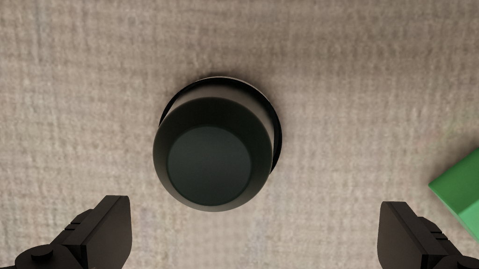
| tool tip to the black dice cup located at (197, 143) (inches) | 3.4 |
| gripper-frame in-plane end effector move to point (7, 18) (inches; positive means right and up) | [-6.6, 2.8] |
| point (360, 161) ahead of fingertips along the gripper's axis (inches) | 6.0 |
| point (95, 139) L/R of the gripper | left |
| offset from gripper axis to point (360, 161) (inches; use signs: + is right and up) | [2.9, -1.1] |
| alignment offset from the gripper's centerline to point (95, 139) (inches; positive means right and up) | [-4.5, -0.5] |
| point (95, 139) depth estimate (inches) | 12.1 |
